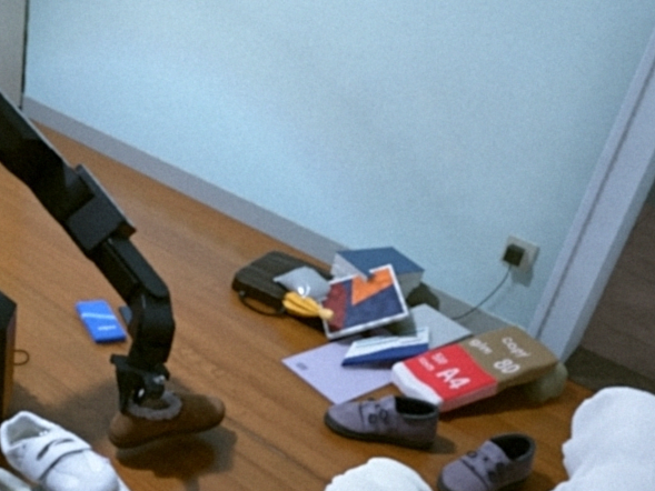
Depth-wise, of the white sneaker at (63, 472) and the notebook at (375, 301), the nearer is the white sneaker.
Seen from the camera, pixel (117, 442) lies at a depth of 1.34 meters.
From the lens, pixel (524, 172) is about 2.01 meters away.
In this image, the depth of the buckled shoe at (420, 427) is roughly 1.60 meters.
